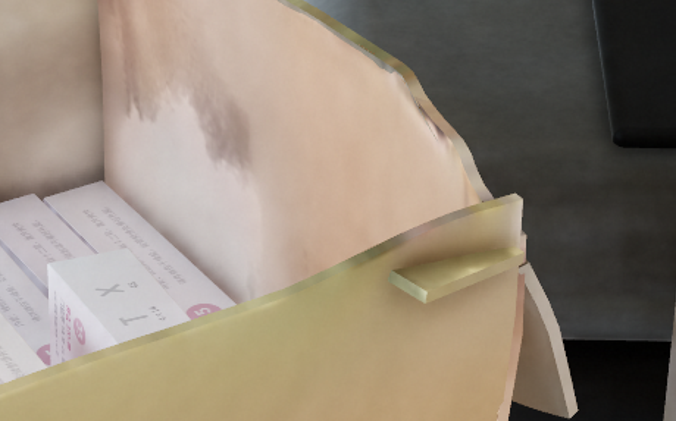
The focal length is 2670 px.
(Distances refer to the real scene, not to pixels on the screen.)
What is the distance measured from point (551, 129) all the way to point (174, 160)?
0.176 metres

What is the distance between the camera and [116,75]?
1045 mm

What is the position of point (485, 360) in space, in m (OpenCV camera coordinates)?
(0.045, 0.046, 0.818)

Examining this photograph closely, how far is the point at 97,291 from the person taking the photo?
89.2 cm

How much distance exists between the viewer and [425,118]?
0.855 metres

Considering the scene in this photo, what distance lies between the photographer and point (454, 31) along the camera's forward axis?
1185mm

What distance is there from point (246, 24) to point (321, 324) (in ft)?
0.686

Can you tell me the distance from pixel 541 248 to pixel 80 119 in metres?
0.194

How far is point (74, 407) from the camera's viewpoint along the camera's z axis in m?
0.738

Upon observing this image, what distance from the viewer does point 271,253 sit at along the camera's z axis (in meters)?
0.979

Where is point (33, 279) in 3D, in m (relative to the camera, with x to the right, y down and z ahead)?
(-0.116, 0.026, 1.016)

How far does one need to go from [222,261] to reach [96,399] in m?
0.276

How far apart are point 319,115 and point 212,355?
18.8cm

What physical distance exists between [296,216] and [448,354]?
0.161 m

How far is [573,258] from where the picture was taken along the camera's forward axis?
1.088m

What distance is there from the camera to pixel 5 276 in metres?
1.014

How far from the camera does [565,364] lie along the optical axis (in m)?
0.861

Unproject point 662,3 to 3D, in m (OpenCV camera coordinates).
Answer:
(0.145, -0.092, 1.195)
